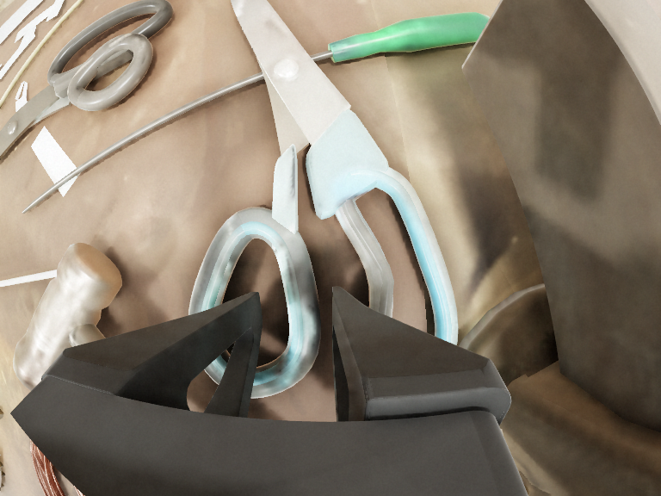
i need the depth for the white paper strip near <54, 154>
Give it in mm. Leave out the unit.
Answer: 125
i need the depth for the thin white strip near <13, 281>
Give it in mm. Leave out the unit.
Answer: 113
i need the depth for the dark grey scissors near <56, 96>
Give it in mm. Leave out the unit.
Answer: 123
